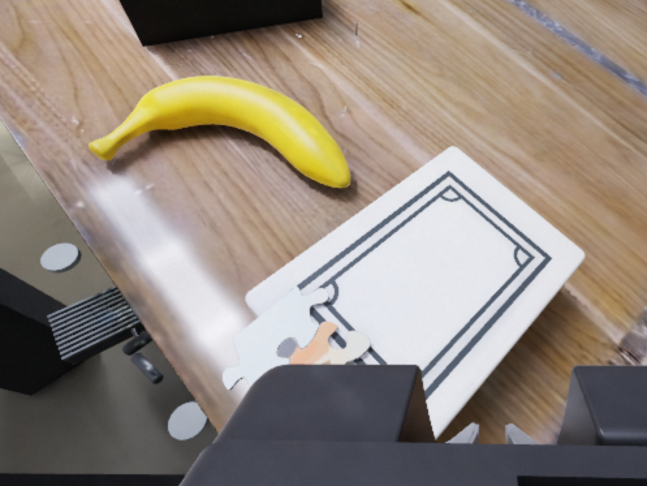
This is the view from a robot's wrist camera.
A straight line from the yellow banana seen at [297, 143] to the spot at [175, 102] would be 9.4 centimetres long.
The estimated depth of the yellow banana seen at [297, 143] from the camera is 31.5 centimetres.
The z-distance from the camera to the spot at [603, 42] is 39.6 centimetres.
Looking at the spot at [477, 237] and the spot at [175, 102], the camera sits closer to the spot at [477, 237].
The spot at [228, 457] is at a depth of 4.4 centimetres.
Given the spot at [370, 129] and the spot at [434, 444], the farther one from the lens is the spot at [370, 129].
The spot at [307, 478] is at a depth of 3.9 centimetres.
From the spot at [370, 129] to the spot at [477, 237] it is 16.2 centimetres.
